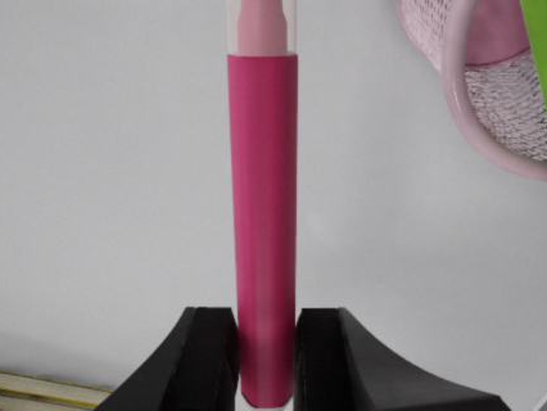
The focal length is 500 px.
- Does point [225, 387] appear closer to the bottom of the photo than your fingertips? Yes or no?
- Yes
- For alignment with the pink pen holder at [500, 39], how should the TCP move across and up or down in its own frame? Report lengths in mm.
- 100mm to the right and 85mm up
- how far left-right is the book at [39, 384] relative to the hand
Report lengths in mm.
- 167mm to the left
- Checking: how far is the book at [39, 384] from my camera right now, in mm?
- 350mm
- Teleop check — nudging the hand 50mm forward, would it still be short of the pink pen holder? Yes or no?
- Yes
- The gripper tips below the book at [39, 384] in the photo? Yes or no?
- No
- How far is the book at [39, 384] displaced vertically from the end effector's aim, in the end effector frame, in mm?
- 140mm down
